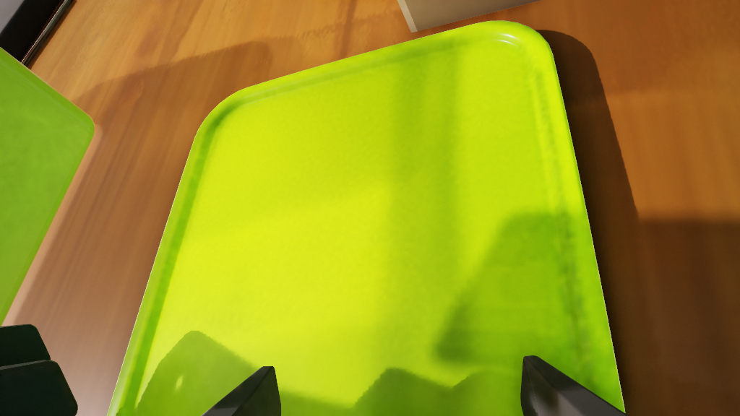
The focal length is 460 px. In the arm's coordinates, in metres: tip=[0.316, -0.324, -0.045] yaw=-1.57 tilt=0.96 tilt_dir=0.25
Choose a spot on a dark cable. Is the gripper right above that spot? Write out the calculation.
Dark cable: pixel (24, 61)
Going straight down, the gripper lands at: (422, 393)
Offset right in the image ≈ -0.309 m
Offset up in the image ≈ 0.276 m
Image right, in the arm's axes = (cos(yaw), sin(yaw)) = (cos(-1.57), sin(-1.57)) = (0.001, -1.000)
Image up, in the arm's axes = (-sin(yaw), cos(yaw)) = (1.000, 0.001)
Move = offset right · image right + offset up · image up = -0.309 · (0.001, -1.000) + 0.276 · (1.000, 0.001) = (0.276, 0.309) m
Target = tip + move = (0.316, -0.324) + (0.276, 0.309) = (0.592, -0.015) m
Length of the move = √(0.276² + 0.309²) = 0.414 m
Lined up (within 0.02 m)? 0.414 ≥ 0.02, so no
